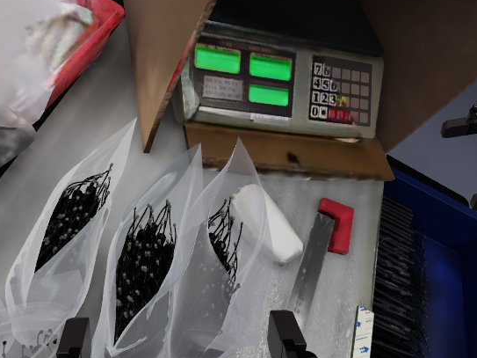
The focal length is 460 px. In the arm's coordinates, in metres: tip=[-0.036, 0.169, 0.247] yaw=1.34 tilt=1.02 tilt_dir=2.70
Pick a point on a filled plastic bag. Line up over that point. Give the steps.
Filled plastic bag: pixel (137, 332)
Spot straight below the gripper: below the picture
Gap right in the picture ≈ 0.012 m
Gap up in the picture ≈ 0.027 m
Picture right, in the arm's axes = (cos(yaw), sin(yaw)) = (cos(1.34), sin(1.34)) = (0.229, 0.973)
Picture up, in the arm's axes = (-sin(yaw), cos(yaw)) = (-0.973, 0.229)
Move = gap right × picture right + gap up × picture up = 0.012 × (0.229, 0.973) + 0.027 × (-0.973, 0.229) = (-0.024, 0.018) m
Target = tip + move = (-0.036, 0.169) + (-0.024, 0.018) = (-0.060, 0.187) m
Distance to move = √((-0.024)² + 0.018²) = 0.030 m
Already lined up (within 0.02 m)? 0.030 ≥ 0.02, so no
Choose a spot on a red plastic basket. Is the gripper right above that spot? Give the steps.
Red plastic basket: pixel (65, 74)
Spot straight below the gripper: below the picture
Gap right in the picture ≈ -0.047 m
Gap up in the picture ≈ 0.326 m
Picture right, in the arm's axes = (cos(yaw), sin(yaw)) = (cos(1.34), sin(1.34)) = (0.229, 0.973)
Picture up, in the arm's axes = (-sin(yaw), cos(yaw)) = (-0.973, 0.229)
Move = gap right × picture right + gap up × picture up = -0.047 × (0.229, 0.973) + 0.326 × (-0.973, 0.229) = (-0.328, 0.029) m
Target = tip + move = (-0.036, 0.169) + (-0.328, 0.029) = (-0.364, 0.198) m
Distance to move = √((-0.328)² + 0.029²) = 0.329 m
Lined up (within 0.02 m)? 0.329 ≥ 0.02, so no
